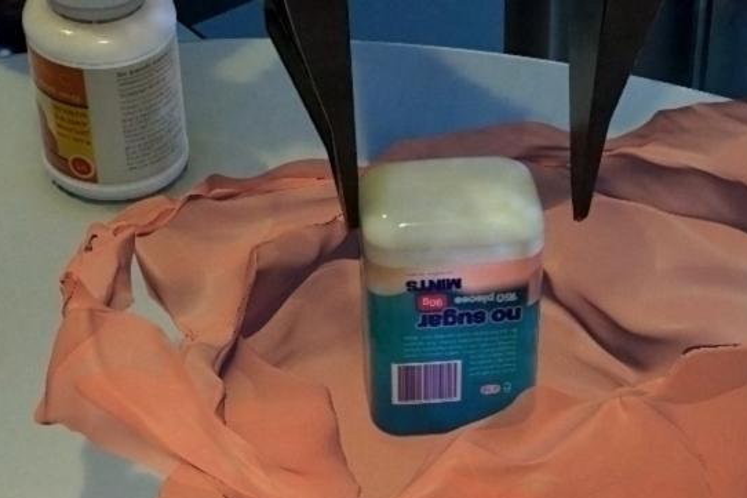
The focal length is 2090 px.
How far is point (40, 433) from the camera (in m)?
0.723
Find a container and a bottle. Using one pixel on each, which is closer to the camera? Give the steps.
Container: at (478, 286), depth ≈ 68.6 cm
Bottle: at (124, 138), depth ≈ 79.4 cm
Comparison: 68.6 < 79.4
Closer: container
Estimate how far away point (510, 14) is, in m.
1.860
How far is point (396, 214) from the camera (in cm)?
66.8
